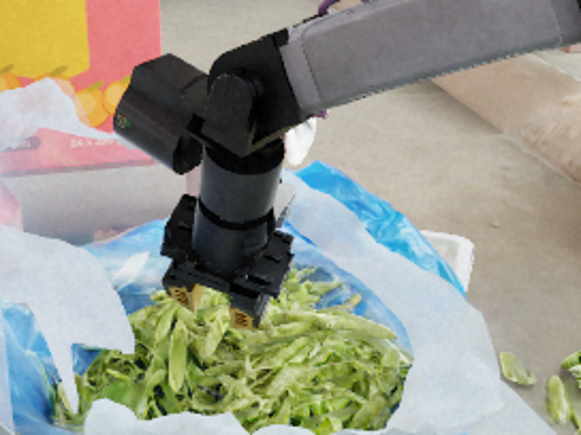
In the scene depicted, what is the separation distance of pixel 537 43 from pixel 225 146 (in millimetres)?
207

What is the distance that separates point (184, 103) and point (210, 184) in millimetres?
59

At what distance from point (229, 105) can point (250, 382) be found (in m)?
0.279

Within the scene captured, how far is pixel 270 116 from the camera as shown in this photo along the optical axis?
56.3 cm

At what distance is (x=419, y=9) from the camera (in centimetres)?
49.7

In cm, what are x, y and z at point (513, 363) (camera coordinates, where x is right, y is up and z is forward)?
(26.3, -17.3, 110.1)

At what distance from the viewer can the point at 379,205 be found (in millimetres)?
1008

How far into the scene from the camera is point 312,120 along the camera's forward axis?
1.210 m

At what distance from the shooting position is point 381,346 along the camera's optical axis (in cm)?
80.7

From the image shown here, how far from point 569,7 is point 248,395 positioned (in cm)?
41.5

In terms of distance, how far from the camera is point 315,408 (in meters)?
0.717

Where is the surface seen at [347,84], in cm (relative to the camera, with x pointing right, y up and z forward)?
(3.3, 8.0, 53.5)

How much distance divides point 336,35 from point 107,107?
564 millimetres

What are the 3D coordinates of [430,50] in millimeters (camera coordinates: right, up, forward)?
(77, 94, 503)

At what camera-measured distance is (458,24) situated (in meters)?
0.489

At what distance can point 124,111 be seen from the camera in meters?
0.634

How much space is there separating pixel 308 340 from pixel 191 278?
14.5cm

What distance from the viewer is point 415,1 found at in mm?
497
